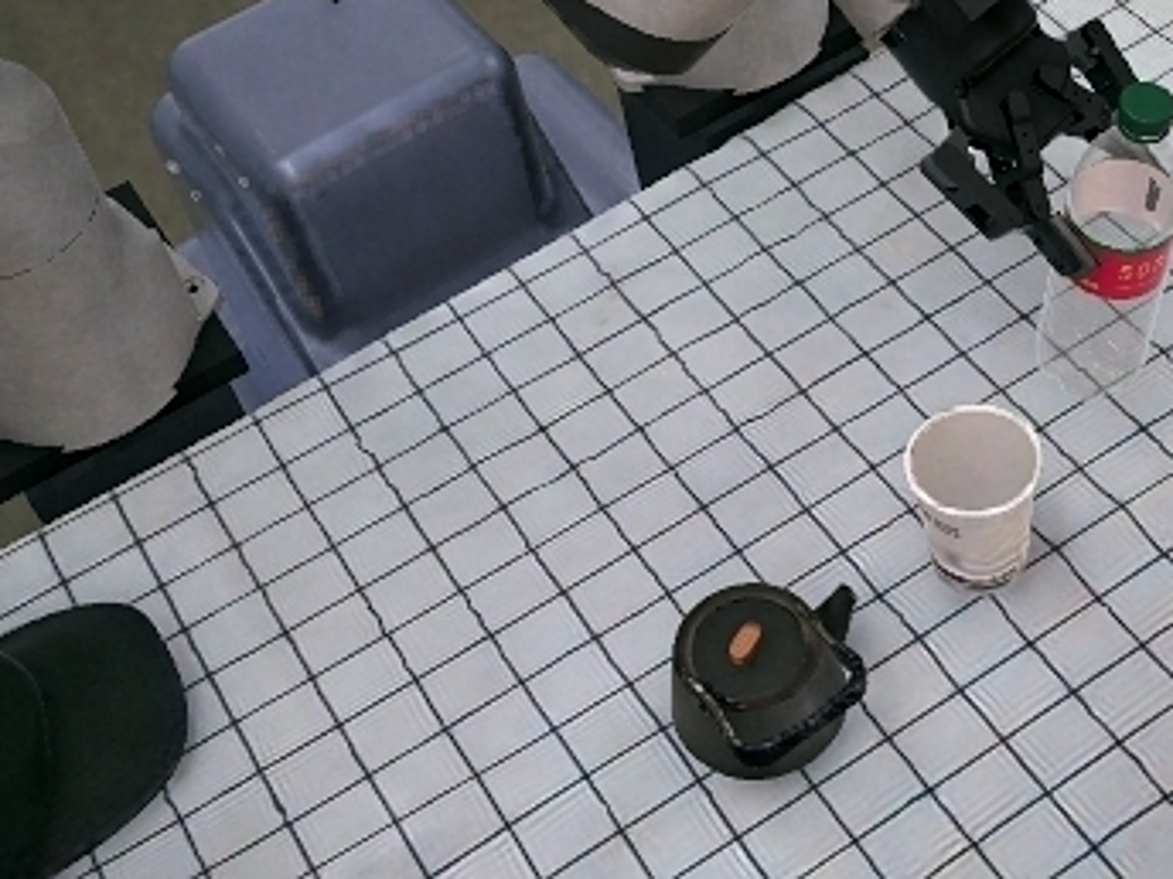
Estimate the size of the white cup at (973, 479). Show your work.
True span ≈ 10.6 cm
Endpoints: (973, 406), (973, 596)
Span in pixels = 596 - 406 = 190 px
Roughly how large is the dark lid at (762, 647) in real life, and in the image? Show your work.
True span ≈ 5.9 cm
Endpoints: (693, 647), (803, 647)
Span in pixels = 803 - 693 = 110 px
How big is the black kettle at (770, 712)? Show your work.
True span ≈ 10.0 cm
Endpoints: (770, 586), (770, 780)
Span in pixels = 780 - 586 = 194 px
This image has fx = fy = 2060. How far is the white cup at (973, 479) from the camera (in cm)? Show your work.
Distance from the camera = focal length * true span / span in pixels = 2060 * 10.6 / 190 = 114.9 cm
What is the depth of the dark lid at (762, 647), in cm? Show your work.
Distance from the camera = focal length * true span / span in pixels = 2060 * 5.9 / 110 = 110.5 cm
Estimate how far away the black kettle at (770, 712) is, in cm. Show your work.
Distance from the camera = focal length * true span / span in pixels = 2060 * 10.0 / 194 = 106.2 cm
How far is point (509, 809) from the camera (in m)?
1.085
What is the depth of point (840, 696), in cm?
102.4
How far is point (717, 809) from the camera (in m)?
1.077
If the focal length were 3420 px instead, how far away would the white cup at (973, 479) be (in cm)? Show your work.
Distance from the camera = focal length * true span / span in pixels = 3420 * 10.6 / 190 = 190.8 cm
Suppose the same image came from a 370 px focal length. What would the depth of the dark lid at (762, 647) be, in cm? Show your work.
Distance from the camera = focal length * true span / span in pixels = 370 * 5.9 / 110 = 19.8 cm
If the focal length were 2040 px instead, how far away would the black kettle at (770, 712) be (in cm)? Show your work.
Distance from the camera = focal length * true span / span in pixels = 2040 * 10.0 / 194 = 105.2 cm
